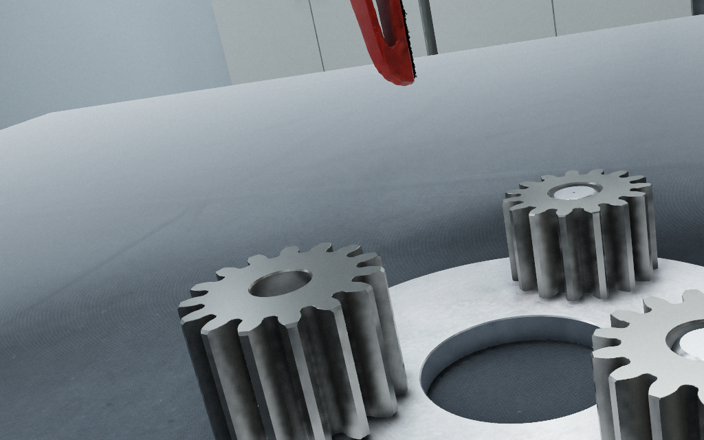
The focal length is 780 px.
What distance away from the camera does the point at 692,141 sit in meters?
0.362

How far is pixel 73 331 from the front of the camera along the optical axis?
29.6 cm

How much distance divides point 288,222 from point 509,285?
0.511 feet

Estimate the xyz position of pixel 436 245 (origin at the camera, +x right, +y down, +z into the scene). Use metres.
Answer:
(0.033, 0.010, 0.303)

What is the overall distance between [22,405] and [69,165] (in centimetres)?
42.9

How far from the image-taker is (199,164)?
538mm

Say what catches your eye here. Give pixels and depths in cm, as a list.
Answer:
- gear (602, 249): 21.1 cm

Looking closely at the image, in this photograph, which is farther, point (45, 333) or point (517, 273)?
point (45, 333)

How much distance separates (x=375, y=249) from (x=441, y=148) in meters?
0.148

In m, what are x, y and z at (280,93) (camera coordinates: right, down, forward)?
(-0.071, -0.126, 0.785)

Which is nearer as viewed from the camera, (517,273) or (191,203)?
(517,273)

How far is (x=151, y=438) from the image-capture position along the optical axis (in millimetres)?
211

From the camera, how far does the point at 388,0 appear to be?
0.212 m

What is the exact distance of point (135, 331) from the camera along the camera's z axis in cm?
28.4

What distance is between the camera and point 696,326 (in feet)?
0.478

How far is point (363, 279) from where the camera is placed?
181 millimetres

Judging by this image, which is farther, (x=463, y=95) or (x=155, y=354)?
(x=463, y=95)
